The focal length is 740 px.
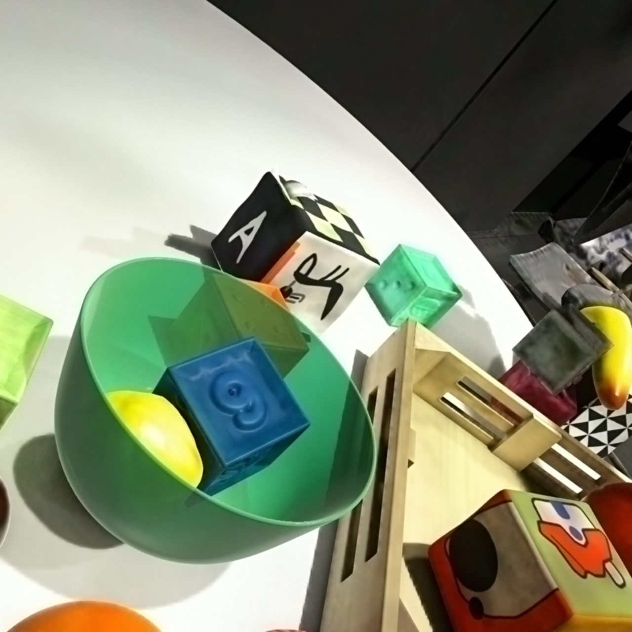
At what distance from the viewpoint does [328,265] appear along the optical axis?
0.509 metres

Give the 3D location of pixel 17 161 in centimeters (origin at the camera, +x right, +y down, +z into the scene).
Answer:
(-19.9, -10.3, 49.5)

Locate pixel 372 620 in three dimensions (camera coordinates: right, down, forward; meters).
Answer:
(0.025, 0.137, 0.335)

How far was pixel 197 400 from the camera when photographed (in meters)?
0.346

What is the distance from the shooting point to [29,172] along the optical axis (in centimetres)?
49.5

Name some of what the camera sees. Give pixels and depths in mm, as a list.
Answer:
- grey cube (570,349): 629 mm

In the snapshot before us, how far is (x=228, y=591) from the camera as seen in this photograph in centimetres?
35.7

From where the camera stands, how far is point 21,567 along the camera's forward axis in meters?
0.303

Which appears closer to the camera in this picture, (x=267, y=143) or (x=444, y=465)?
(x=444, y=465)

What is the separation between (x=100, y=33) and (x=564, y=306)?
0.510 m

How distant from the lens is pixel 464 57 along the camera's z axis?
208.7cm

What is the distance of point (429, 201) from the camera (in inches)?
39.86

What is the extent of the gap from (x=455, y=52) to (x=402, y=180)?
3.890 feet

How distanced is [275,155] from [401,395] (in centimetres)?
38.9

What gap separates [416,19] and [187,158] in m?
1.281

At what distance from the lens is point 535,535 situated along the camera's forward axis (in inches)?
15.69

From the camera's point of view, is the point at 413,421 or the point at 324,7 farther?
the point at 324,7

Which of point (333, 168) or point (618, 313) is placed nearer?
point (618, 313)
